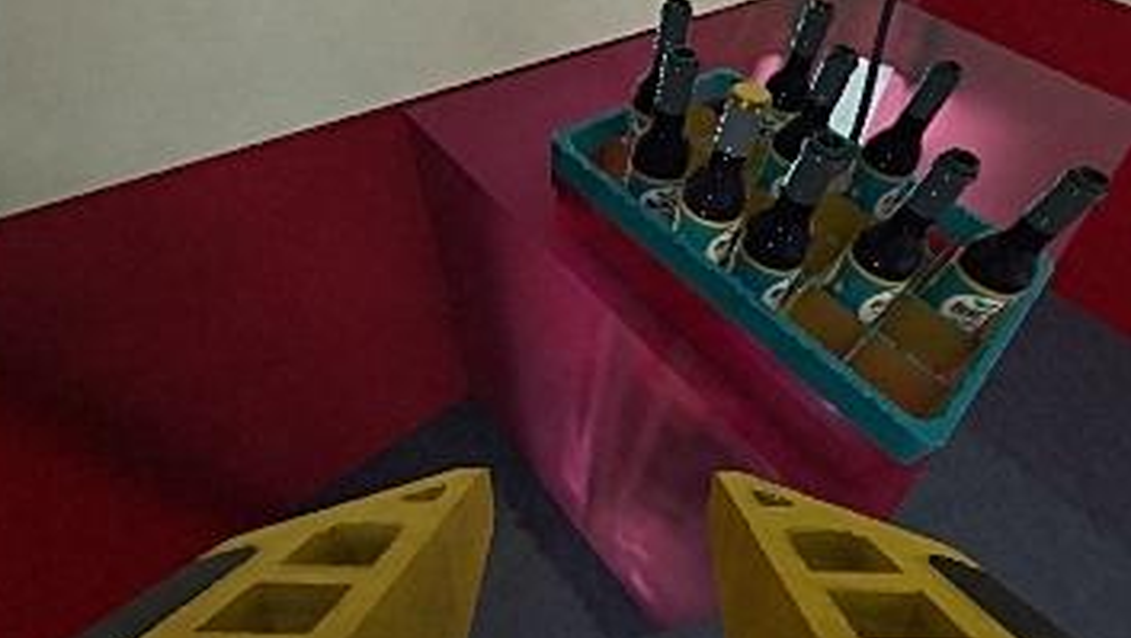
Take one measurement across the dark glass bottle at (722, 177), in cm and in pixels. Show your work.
Physical size ≈ 12.4 cm
Endpoints: (694, 242), (763, 86)
Size in the image = √((763 − 694)² + (242 − 86)²) = 171 px
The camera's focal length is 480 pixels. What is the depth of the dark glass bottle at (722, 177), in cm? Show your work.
Distance = focal length × physical size ÷ size in the image = 480 × 12.4 ÷ 171 = 34.8 cm
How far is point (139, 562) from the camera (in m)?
0.427
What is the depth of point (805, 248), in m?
0.346
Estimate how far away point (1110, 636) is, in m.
1.093
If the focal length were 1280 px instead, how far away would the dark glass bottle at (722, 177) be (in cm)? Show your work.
Distance = focal length × physical size ÷ size in the image = 1280 × 12.4 ÷ 171 = 92.8 cm
